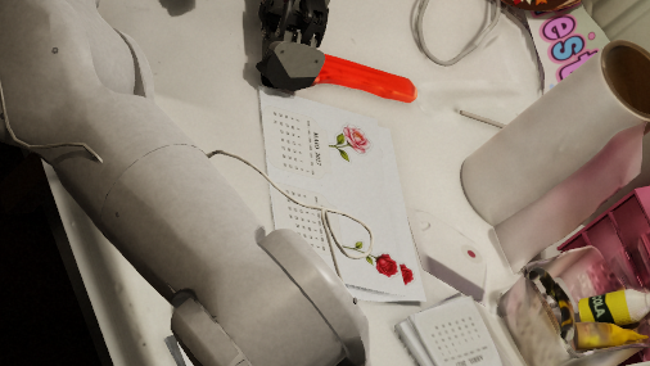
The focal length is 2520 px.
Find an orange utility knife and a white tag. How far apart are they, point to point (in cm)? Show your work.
Orange utility knife: pixel (350, 75), depth ≈ 255.3 cm
White tag: pixel (436, 236), depth ≈ 253.2 cm
Gap across the image ≈ 18.5 cm
Depth gap = 255.3 - 253.2 = 2.1 cm
Distance = √(gap across the image² + depth gap²) = √(18.5² + 2.1²) = 18.6 cm
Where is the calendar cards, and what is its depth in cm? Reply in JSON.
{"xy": [452, 353], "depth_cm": 244.1}
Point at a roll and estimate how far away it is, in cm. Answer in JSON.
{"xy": [551, 189], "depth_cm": 253.6}
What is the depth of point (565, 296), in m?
2.523
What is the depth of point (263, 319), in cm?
169.3
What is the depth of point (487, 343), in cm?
247.4
